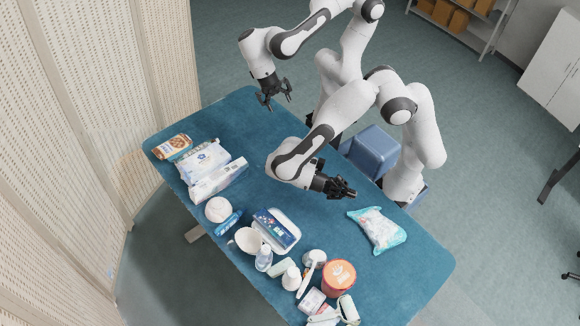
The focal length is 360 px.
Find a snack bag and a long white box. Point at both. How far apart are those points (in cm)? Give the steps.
Snack bag: at (383, 229), depth ≈ 141.9 cm
Long white box: at (208, 190), depth ≈ 141.0 cm
Offset in the image plane ≈ 72.2 cm
Depth offset = 141.9 − 141.0 = 0.9 cm
Total distance = √(offset in the image plane² + depth offset²) = √(72.2² + 0.9²) = 72.2 cm
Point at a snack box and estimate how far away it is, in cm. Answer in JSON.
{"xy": [181, 138], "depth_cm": 153.5}
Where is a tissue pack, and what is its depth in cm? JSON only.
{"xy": [188, 170], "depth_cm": 138.7}
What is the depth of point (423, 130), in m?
1.157
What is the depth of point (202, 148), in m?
1.454
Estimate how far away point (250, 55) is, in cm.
115.5
